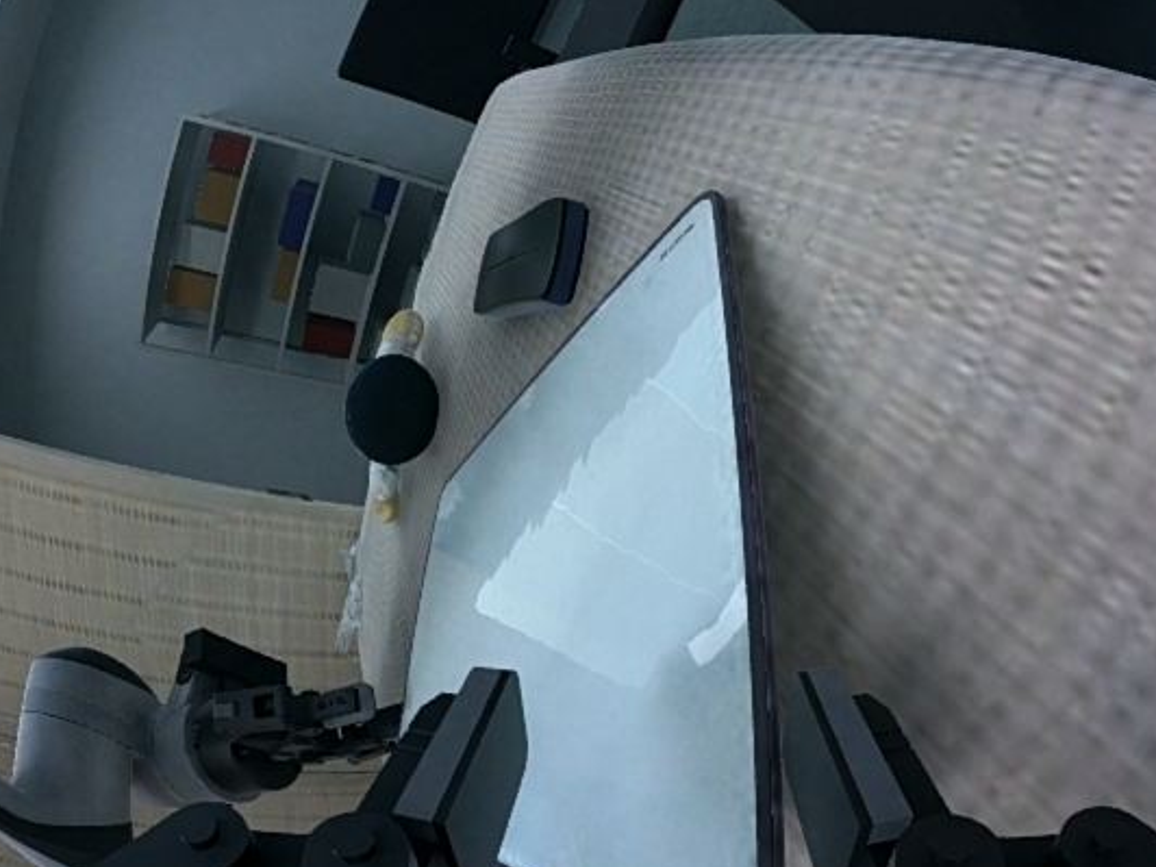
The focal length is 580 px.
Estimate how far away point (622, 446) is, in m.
0.180
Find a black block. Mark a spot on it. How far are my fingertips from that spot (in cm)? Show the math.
Where the fingertips would meet: at (654, 733), depth ~ 8.2 cm
Black block: at (542, 248), depth ~ 28.1 cm
Ahead = object depth - fingertip depth = 28.1 - 8.2 = 19.9 cm
Right of the fingertips ~ -5.8 cm
Down from the fingertips ~ -12.1 cm
Straight-line distance = sqrt(ahead**2 + right**2 + down**2) = sqrt(19.9**2 + (-5.8)**2 + (-12.1)**2) = 24.0 cm
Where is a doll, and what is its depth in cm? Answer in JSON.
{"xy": [374, 420], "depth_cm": 39.7}
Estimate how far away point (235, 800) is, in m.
0.253
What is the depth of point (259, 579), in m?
0.617
